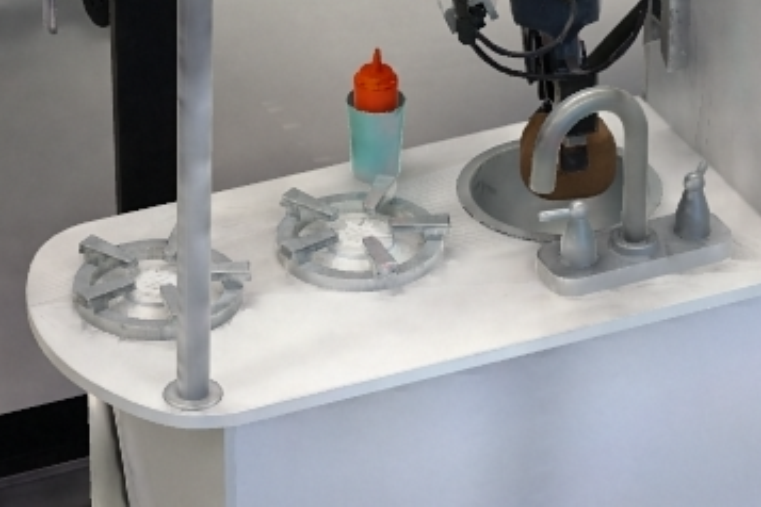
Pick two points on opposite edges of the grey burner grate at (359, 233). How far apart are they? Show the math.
Actual span ≈ 13.5 cm
Edge pixels: (277, 233), (449, 233)
Apparent span = 449 - 277 = 172 px
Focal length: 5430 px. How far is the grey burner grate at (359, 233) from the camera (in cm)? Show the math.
Depth = focal length · actual span / apparent span = 5430 · 13.5 / 172 = 426.2 cm
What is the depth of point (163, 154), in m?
4.571
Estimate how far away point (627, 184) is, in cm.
420.0
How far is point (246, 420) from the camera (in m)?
4.053
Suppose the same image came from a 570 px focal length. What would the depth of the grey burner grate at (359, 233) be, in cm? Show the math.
Depth = focal length · actual span / apparent span = 570 · 13.5 / 172 = 44.7 cm
